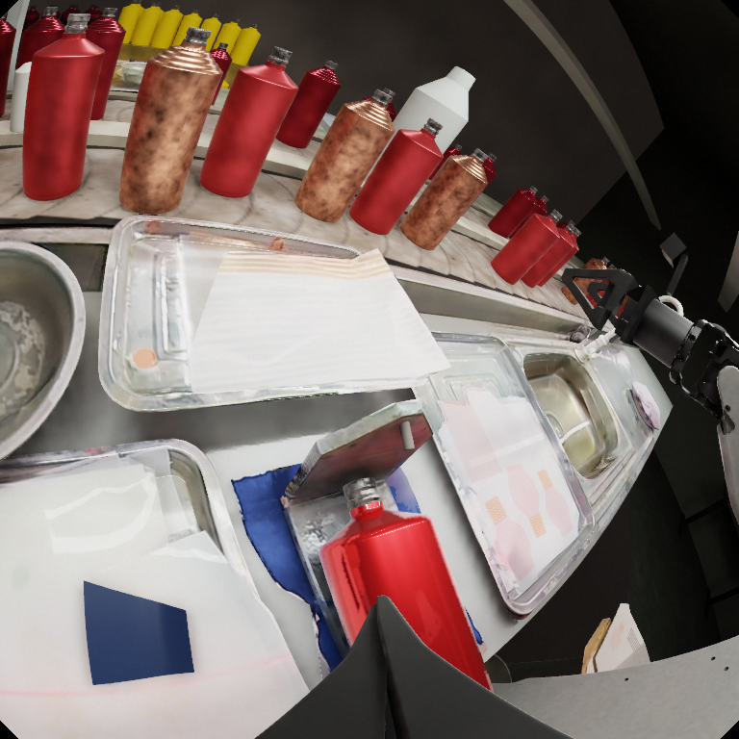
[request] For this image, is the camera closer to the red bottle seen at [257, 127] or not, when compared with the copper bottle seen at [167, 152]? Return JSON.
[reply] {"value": false}
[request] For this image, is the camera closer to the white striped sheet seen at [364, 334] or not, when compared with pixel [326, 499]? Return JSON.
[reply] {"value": false}
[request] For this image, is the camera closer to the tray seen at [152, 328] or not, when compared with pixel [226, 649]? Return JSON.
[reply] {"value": false}
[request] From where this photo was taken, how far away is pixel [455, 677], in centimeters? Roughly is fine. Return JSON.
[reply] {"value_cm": 4}
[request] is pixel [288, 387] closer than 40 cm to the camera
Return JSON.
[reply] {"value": true}
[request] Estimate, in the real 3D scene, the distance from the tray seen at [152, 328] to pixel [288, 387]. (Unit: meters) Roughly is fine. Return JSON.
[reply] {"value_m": 0.12}
